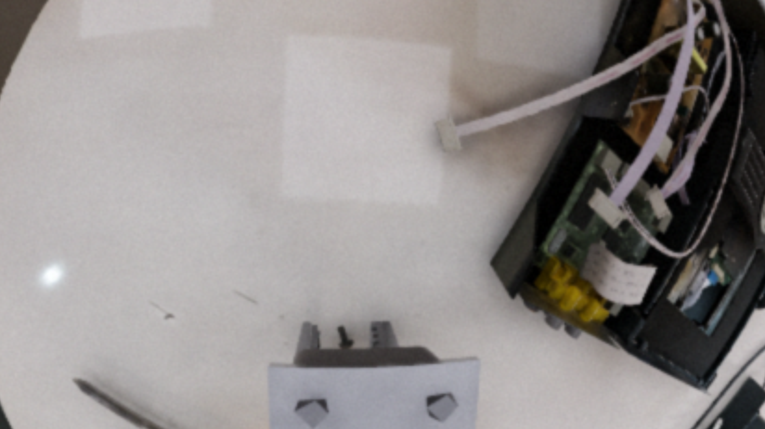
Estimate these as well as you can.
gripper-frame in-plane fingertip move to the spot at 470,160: Right by 45 millimetres, then up by 68 millimetres.
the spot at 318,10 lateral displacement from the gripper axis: Left by 10 millimetres.
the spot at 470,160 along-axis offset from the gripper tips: 14 millimetres.
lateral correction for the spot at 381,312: Right.
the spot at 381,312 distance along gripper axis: 15 millimetres.
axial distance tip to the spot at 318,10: 14 millimetres.
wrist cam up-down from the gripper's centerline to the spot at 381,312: Up by 6 millimetres.
